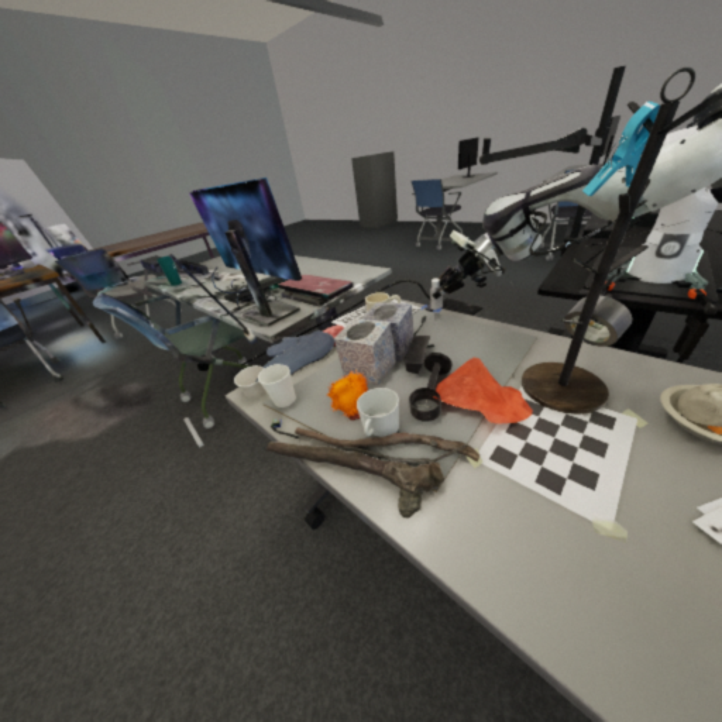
Depth estimate for the chair near x=192, y=337, please. 171.9 cm
Who is nearer to the camera, the stand near x=545, y=388 or the monitor near x=240, y=240? the stand
What's the camera depth reading for the orange-red crumpled sheet near x=477, y=380? 71.2 cm
